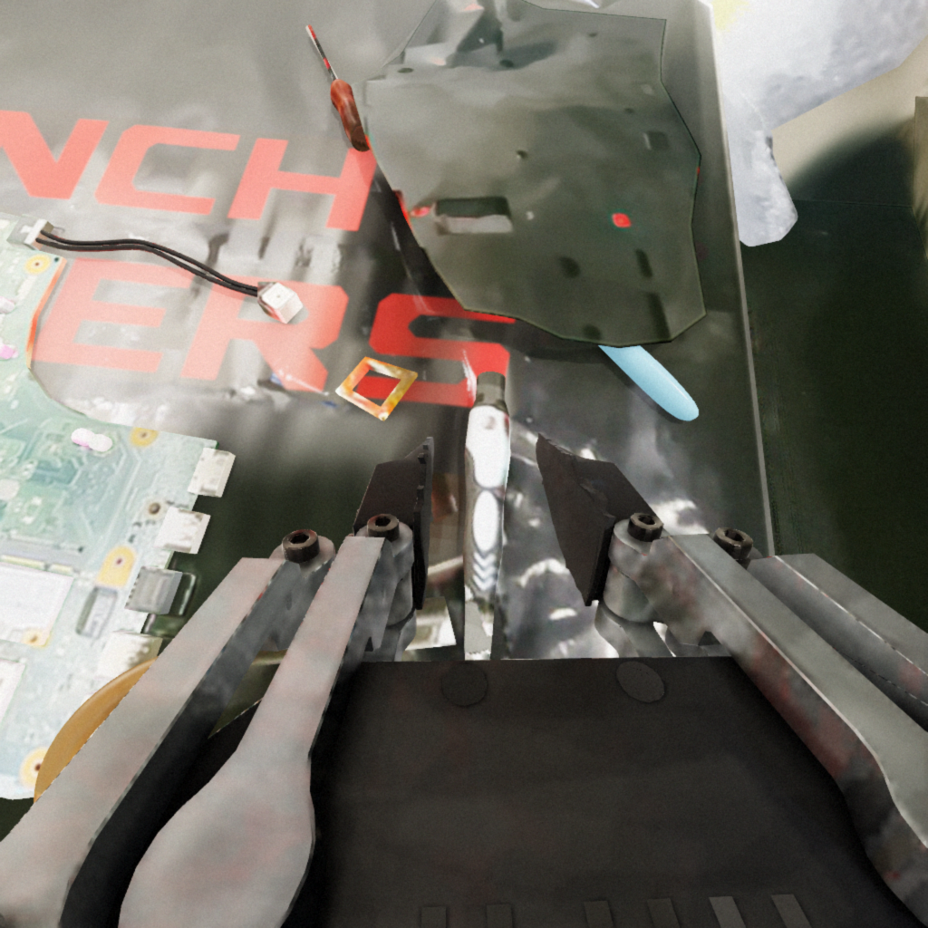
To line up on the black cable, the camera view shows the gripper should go up.
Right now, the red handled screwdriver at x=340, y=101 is 189 mm from the gripper tips.
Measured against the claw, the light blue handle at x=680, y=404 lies right.
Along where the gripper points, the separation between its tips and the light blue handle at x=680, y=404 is 21 mm.
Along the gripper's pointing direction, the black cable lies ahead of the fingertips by 52 mm.
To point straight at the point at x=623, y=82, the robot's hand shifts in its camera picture up.
